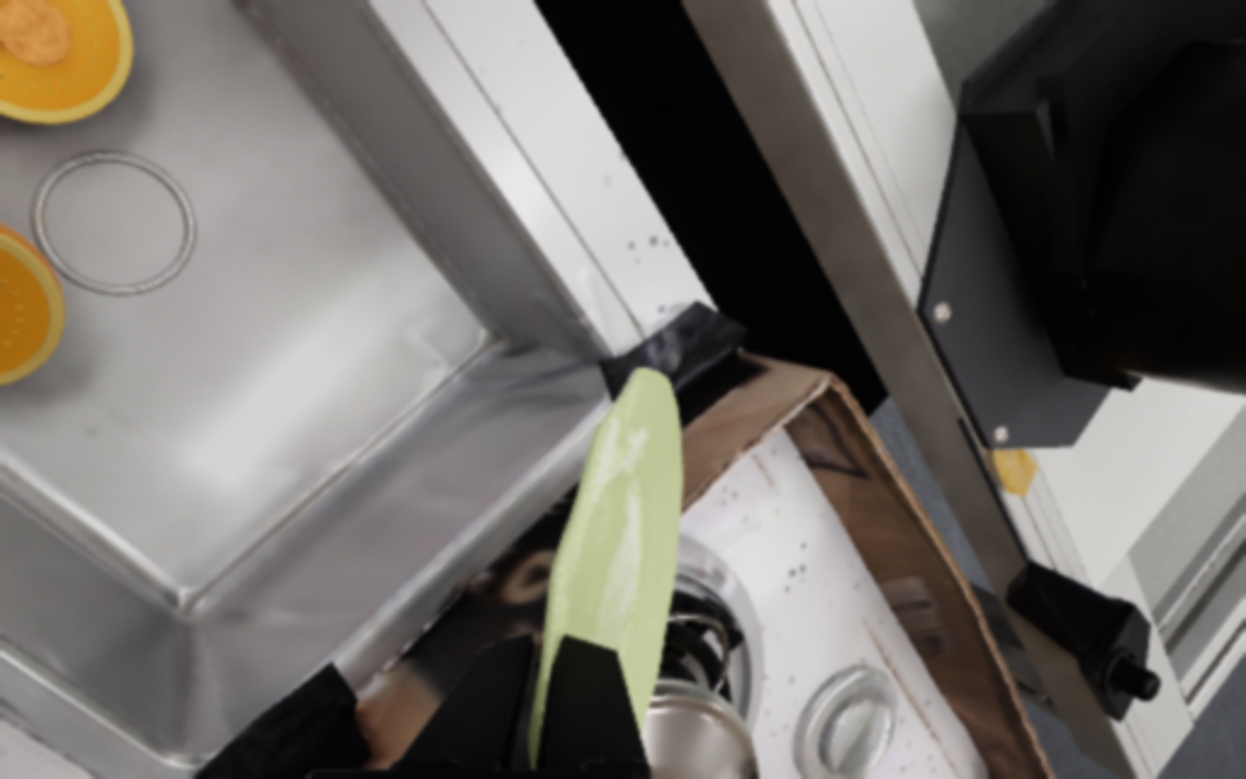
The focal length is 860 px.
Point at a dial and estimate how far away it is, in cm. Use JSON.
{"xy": [855, 751], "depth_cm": 32.4}
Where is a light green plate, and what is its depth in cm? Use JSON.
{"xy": [633, 524], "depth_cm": 17.5}
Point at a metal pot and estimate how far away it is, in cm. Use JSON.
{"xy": [670, 685], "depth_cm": 22.4}
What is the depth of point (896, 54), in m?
0.254
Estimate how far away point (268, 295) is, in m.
0.261
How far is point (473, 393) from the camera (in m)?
0.288
